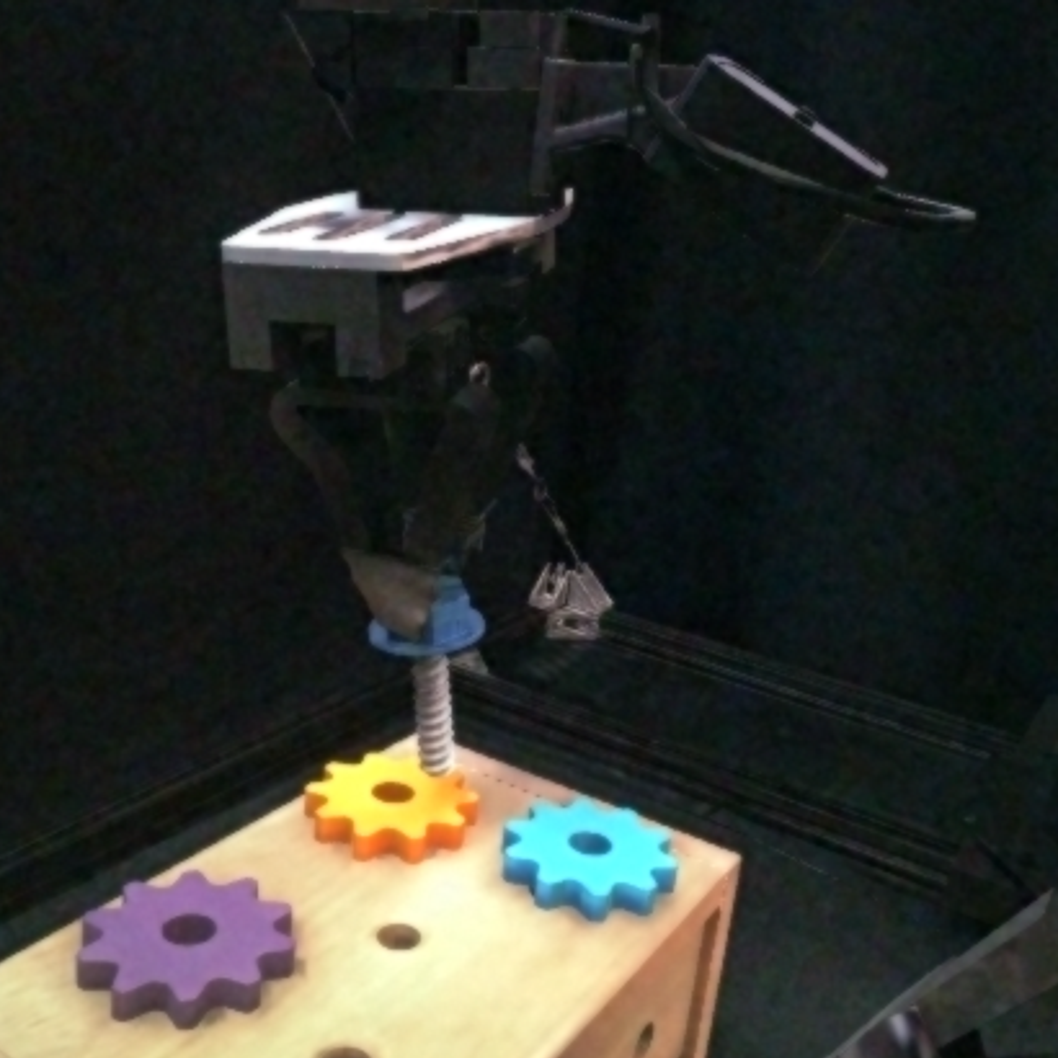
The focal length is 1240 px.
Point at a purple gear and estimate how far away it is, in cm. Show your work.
Position in the image: (135, 971)
Edge pixels: (82, 935), (293, 963)
Size in the image = √((293 - 82)² + (963 - 935)²) = 213 px
Actual size ≈ 5.3 cm
Depth = focal length × actual size / size in the image = 1240 × 5.3 / 213 = 30.9 cm
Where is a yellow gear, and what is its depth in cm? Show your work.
Position in the image: (362, 806)
Edge pixels: (304, 804), (477, 813)
Size in the image = √((477 - 304)² + (813 - 804)²) = 173 px
Actual size ≈ 5.3 cm
Depth = focal length × actual size / size in the image = 1240 × 5.3 / 173 = 38.0 cm
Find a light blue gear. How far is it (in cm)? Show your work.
Position in the image: (535, 855)
Edge pixels: (503, 842), (675, 878)
Size in the image = √((675 - 503)² + (878 - 842)²) = 176 px
Actual size ≈ 5.2 cm
Depth = focal length × actual size / size in the image = 1240 × 5.2 / 176 = 36.6 cm
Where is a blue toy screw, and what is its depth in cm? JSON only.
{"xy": [460, 628], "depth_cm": 35.5}
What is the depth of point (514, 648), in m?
0.862
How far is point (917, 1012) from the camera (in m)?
0.210
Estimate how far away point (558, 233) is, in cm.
81.8
